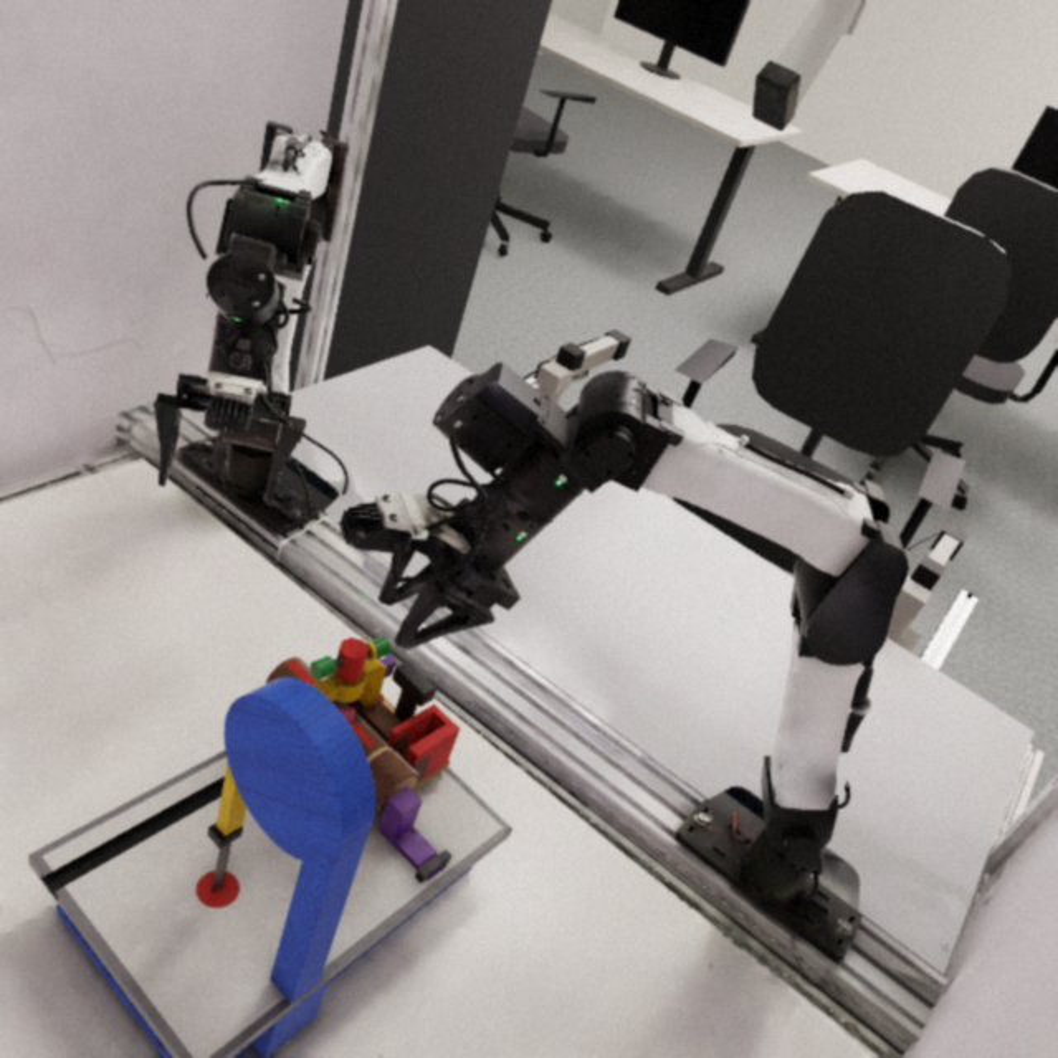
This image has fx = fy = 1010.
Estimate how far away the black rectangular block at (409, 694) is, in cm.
98.5
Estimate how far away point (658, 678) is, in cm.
127.0
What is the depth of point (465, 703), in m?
1.17
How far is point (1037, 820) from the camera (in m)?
1.15
